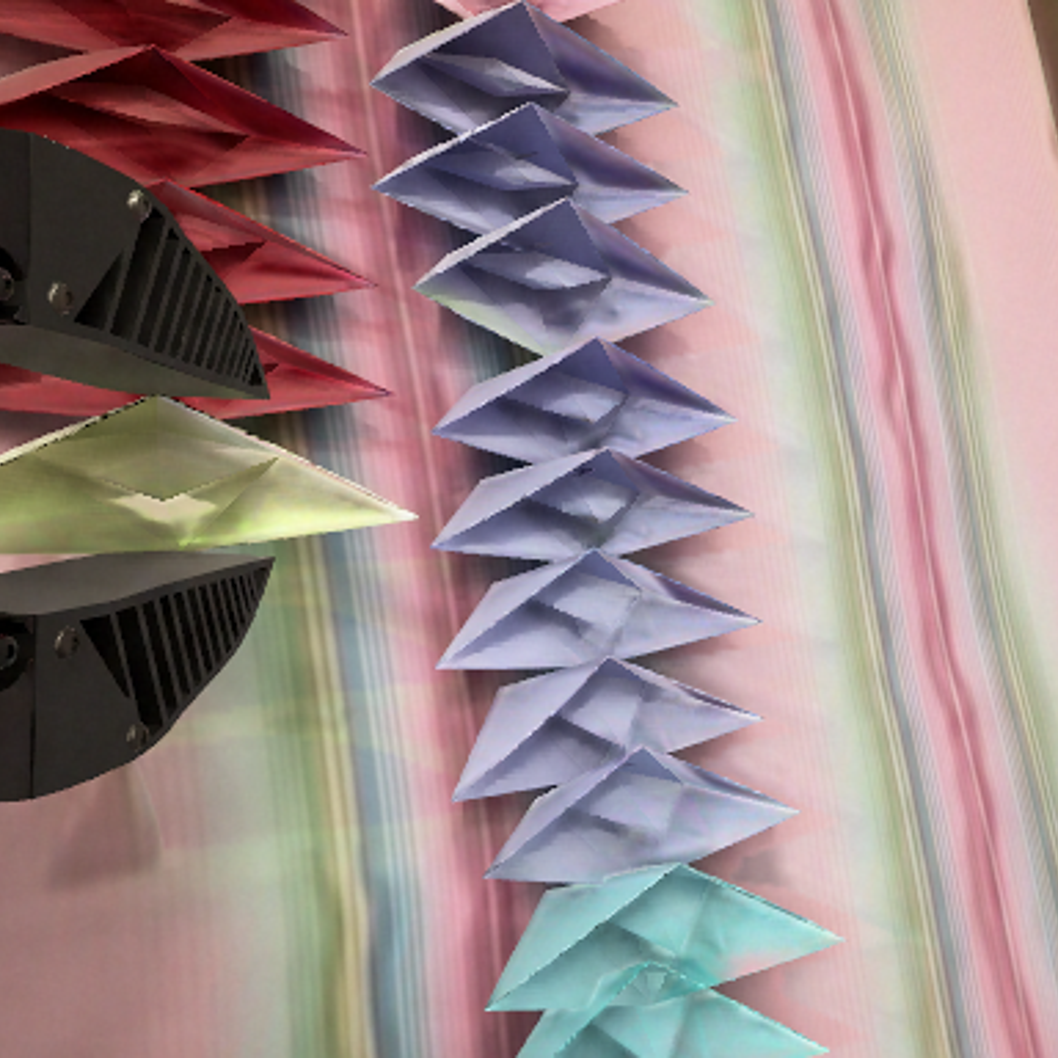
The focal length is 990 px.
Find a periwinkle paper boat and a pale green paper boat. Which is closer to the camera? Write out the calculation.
Periwinkle paper boat: pixel (557, 59), depth ≈ 26.5 cm
Pale green paper boat: pixel (185, 483), depth ≈ 17.6 cm
Comparison: 17.6 < 26.5
Closer to the camera: pale green paper boat
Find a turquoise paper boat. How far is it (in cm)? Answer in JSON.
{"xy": [637, 913], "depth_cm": 23.4}
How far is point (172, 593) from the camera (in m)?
0.144
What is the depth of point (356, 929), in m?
0.218
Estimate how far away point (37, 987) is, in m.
0.189
